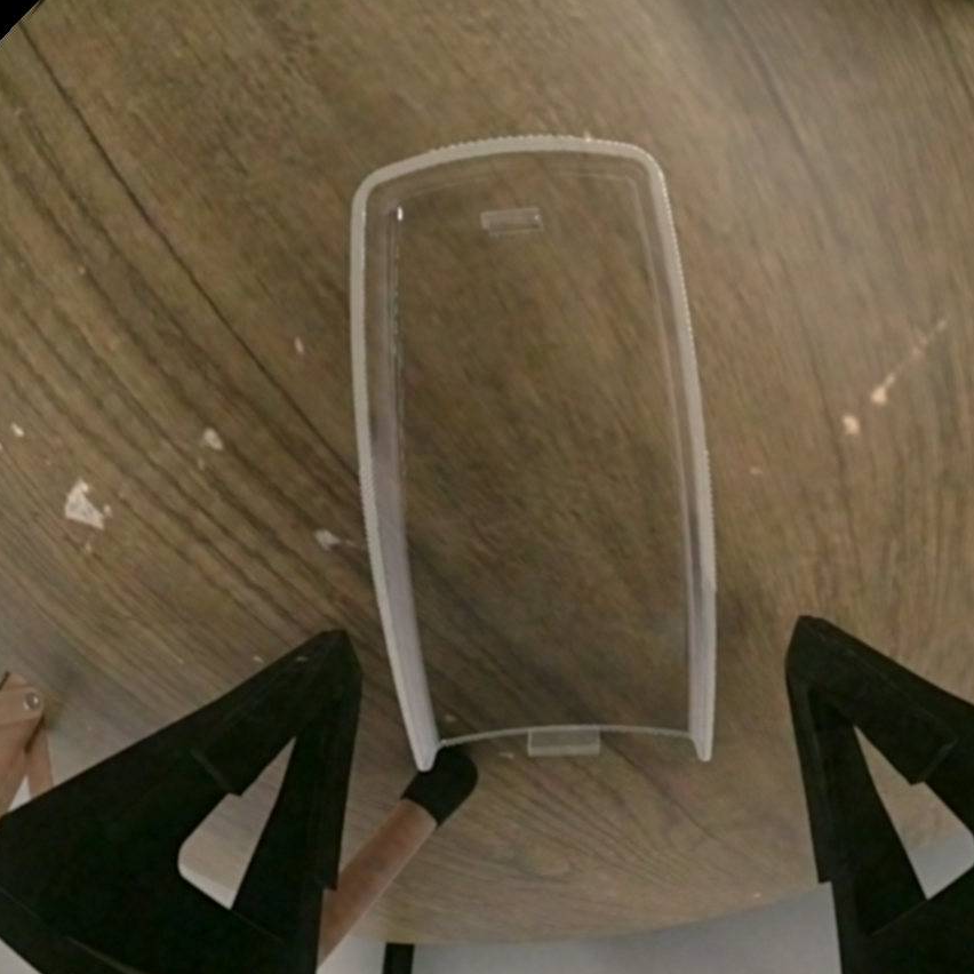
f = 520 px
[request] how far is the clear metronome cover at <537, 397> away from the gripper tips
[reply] 0.048m
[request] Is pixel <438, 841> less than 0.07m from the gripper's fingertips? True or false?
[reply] false
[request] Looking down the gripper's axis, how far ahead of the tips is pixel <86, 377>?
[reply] 0.011m
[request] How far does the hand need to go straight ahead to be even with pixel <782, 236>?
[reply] 0.012m
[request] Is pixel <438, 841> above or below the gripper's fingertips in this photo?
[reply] below
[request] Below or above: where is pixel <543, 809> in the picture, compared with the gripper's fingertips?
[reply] below
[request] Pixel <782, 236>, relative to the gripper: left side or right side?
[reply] right
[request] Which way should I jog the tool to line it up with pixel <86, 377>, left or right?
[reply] left
